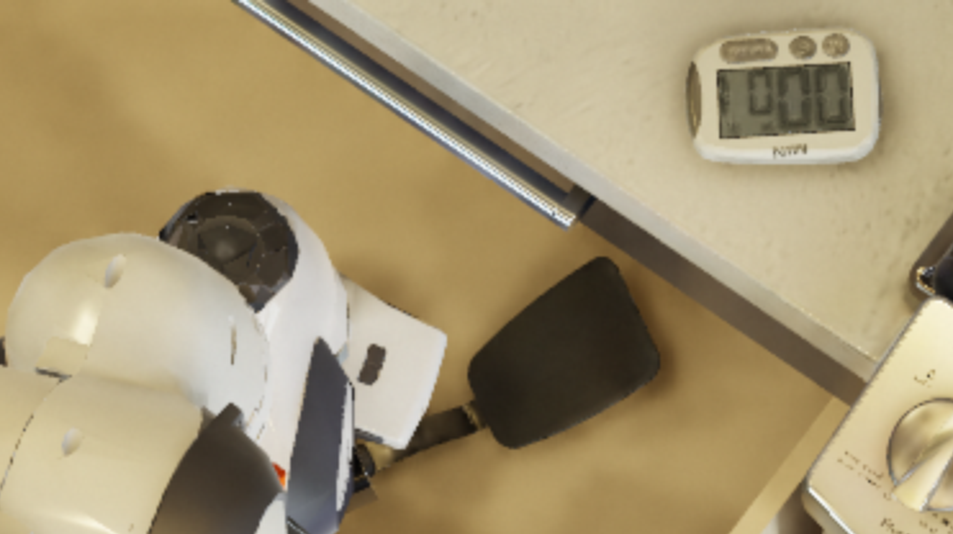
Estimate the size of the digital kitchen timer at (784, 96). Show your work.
Physical span ~ 9.1 cm
Opposite edges: (685, 96), (880, 96)
Span in pixels = 880 - 685 = 195 px
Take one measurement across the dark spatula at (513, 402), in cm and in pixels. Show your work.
Physical span ~ 6.6 cm
Opposite edges: (478, 349), (540, 441)
Span in pixels = sqrt((540 - 478)**2 + (441 - 349)**2) = 111 px
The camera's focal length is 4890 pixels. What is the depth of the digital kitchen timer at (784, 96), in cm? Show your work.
Distance = focal length * physical span / span in pixels = 4890 * 9.1 / 195 = 228.2 cm
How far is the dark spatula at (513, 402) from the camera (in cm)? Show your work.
Distance = focal length * physical span / span in pixels = 4890 * 6.6 / 111 = 290.8 cm
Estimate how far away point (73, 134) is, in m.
2.846
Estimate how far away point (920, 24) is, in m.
2.315
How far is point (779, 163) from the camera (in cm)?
229.4
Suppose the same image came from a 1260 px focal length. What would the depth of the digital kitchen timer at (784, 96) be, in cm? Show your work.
Distance = focal length * physical span / span in pixels = 1260 * 9.1 / 195 = 58.8 cm
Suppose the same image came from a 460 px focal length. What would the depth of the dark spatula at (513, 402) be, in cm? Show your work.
Distance = focal length * physical span / span in pixels = 460 * 6.6 / 111 = 27.4 cm
